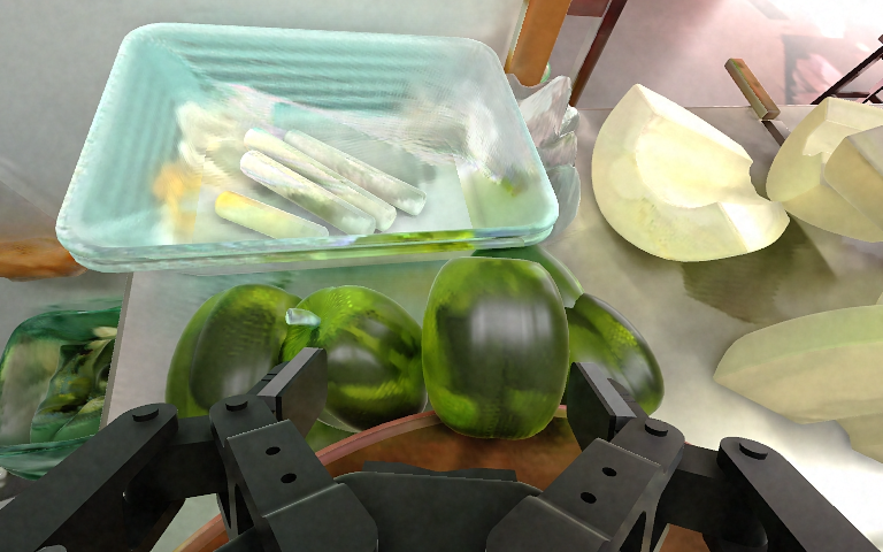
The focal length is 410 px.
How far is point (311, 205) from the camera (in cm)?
34.9
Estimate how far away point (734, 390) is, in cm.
35.1
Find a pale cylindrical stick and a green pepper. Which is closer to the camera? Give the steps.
Pale cylindrical stick: pixel (252, 161), depth ≈ 35.7 cm
Green pepper: pixel (503, 316), depth ≈ 20.7 cm
Depths: 20.7 < 35.7
Closer to the camera: green pepper
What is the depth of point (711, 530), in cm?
9.0
